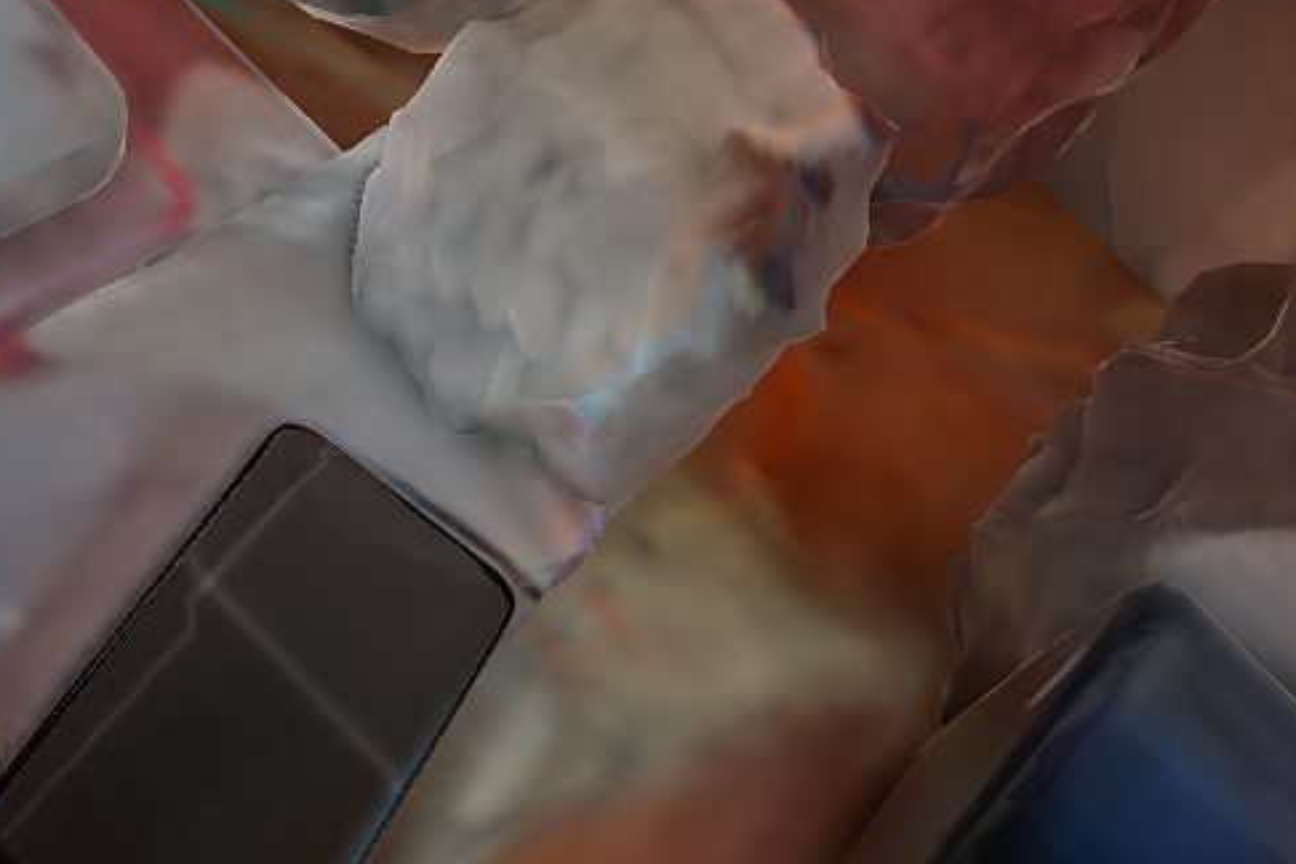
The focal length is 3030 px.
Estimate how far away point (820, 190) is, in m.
0.683
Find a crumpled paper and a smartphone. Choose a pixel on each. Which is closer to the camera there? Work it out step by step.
Crumpled paper: at (734, 172), depth ≈ 65.9 cm
Smartphone: at (302, 734), depth ≈ 57.7 cm
Comparison: 57.7 < 65.9
Answer: smartphone
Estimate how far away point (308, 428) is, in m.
0.629
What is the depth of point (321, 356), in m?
0.649
